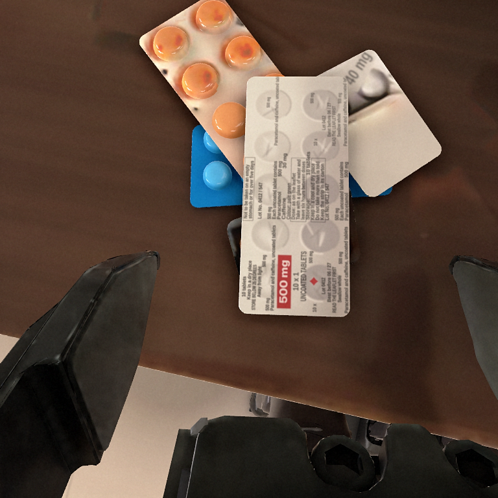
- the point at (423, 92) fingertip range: 5 inches
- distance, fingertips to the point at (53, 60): 7 inches
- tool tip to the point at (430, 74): 5 inches
